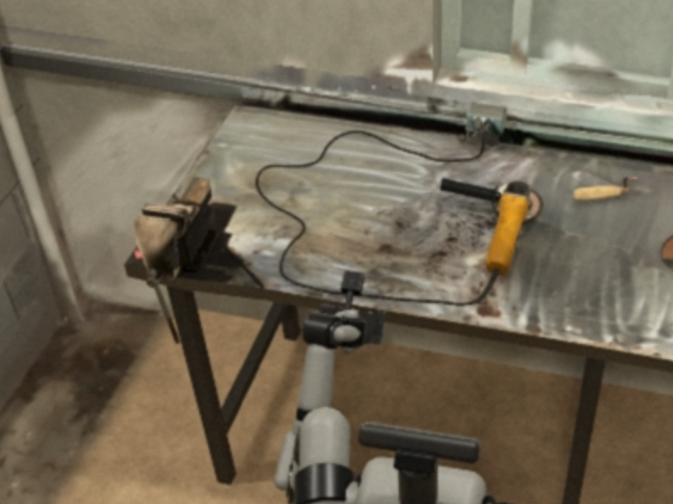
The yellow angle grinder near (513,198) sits 2.38m from the camera.
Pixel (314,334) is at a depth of 1.89m.
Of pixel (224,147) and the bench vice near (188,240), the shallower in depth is the bench vice near (188,240).
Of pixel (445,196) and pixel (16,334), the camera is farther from pixel (16,334).
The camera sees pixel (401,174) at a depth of 2.62m.
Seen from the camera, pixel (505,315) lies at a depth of 2.23m.
